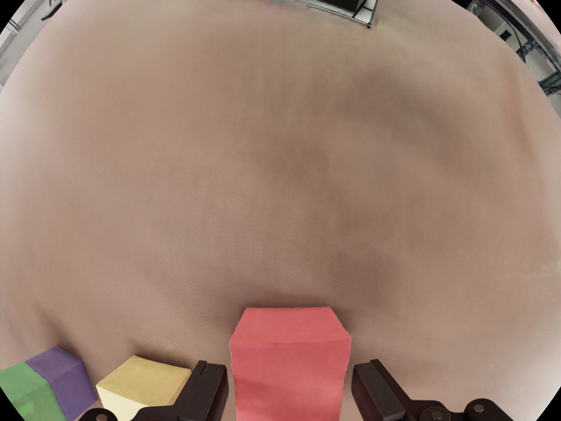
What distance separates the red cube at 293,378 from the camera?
Its depth is about 93 millimetres.
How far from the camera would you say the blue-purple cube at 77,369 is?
Estimated at 130 millimetres.
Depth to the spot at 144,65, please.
It's 174 millimetres away.
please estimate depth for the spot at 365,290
Its depth is about 154 millimetres.
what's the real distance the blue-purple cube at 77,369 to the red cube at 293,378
It's about 243 millimetres.
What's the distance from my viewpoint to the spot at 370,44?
Its depth is about 175 millimetres.
